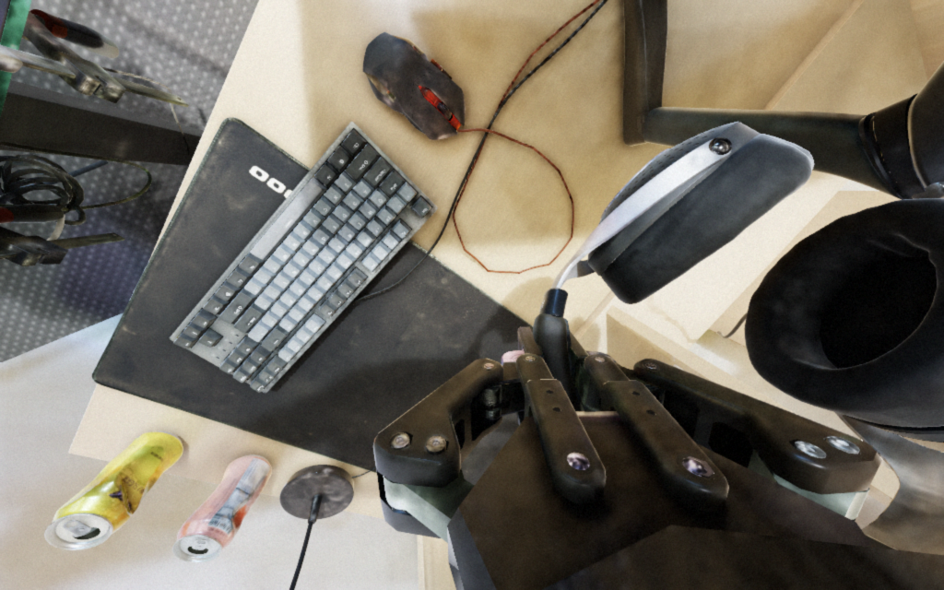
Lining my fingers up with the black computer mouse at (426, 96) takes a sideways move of 3.9 inches to the left.
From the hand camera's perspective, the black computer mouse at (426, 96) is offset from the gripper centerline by 7.9 inches up.
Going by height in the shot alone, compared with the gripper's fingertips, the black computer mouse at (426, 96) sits higher.
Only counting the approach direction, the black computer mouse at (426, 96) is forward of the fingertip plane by 7.6 inches.
